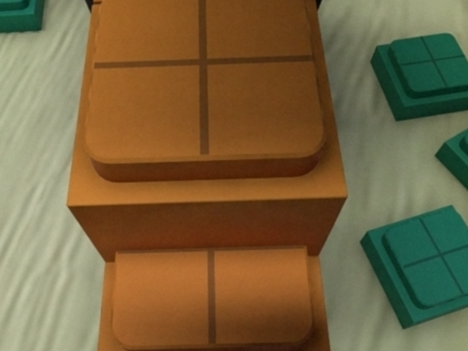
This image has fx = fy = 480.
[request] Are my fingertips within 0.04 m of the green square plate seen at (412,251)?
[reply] No
